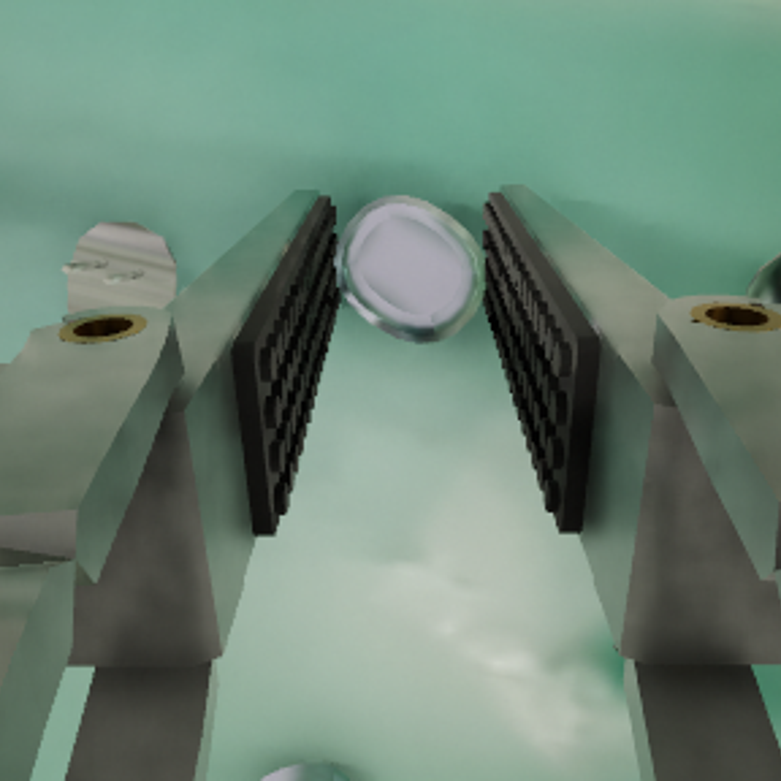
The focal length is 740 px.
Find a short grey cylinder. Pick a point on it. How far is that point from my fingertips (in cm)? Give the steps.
Where the fingertips would meet: pixel (410, 252), depth ~ 13.1 cm
Short grey cylinder: pixel (429, 253), depth ~ 13.8 cm
Ahead = object depth - fingertip depth = 13.8 - 13.1 = 0.7 cm
Right of the fingertips ~ 0.4 cm
Down from the fingertips ~ -0.1 cm
Total distance = sqrt(ahead**2 + right**2 + down**2) = sqrt(0.7**2 + 0.4**2 + (-0.1)**2) = 0.8 cm
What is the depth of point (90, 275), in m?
0.148
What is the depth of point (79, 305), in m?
0.149
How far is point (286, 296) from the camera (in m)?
0.080
